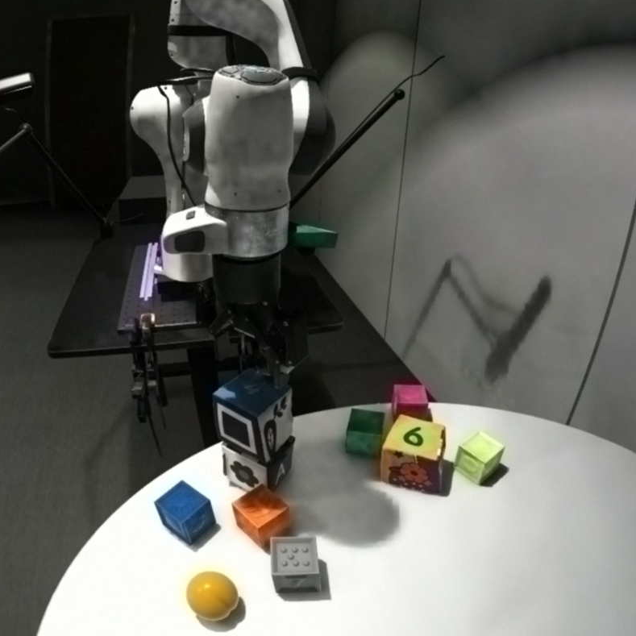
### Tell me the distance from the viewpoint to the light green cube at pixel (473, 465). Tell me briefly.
It's 62.1 cm away.

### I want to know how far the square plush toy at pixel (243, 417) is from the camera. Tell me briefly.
It's about 54.6 cm away.

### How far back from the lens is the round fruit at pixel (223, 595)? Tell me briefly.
Close to 42.7 cm.

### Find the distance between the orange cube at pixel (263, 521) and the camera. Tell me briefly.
About 52.2 cm.

